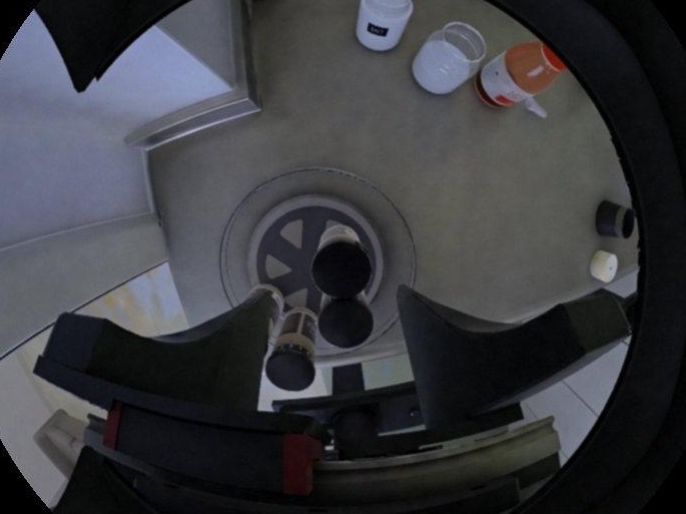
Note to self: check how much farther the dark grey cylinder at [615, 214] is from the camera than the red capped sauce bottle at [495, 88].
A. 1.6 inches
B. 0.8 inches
A
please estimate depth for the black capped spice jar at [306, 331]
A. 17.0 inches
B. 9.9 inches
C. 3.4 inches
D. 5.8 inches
B
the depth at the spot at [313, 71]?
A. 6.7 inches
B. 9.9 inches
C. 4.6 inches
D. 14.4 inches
B
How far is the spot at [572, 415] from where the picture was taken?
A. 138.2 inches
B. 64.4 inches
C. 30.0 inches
C
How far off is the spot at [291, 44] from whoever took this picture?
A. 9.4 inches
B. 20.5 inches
A
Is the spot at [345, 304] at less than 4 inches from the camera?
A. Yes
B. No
B
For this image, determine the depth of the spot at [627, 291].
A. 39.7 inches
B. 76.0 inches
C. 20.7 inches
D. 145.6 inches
C
